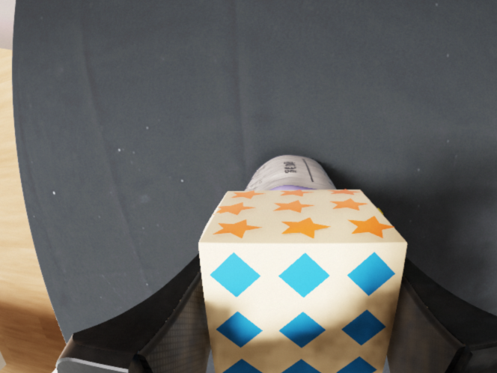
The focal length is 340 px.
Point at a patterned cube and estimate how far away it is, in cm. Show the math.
Location: (311, 266)
Opposite edges: (203, 290), (399, 290)
Span in pixels = 399 - 203 = 196 px
True span ~ 5.5 cm
Distance from the camera = focal length * true span / span in pixels = 340 * 5.5 / 196 = 9.5 cm
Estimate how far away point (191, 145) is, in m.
0.244
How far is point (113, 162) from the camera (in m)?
0.247
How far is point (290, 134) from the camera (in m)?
0.241
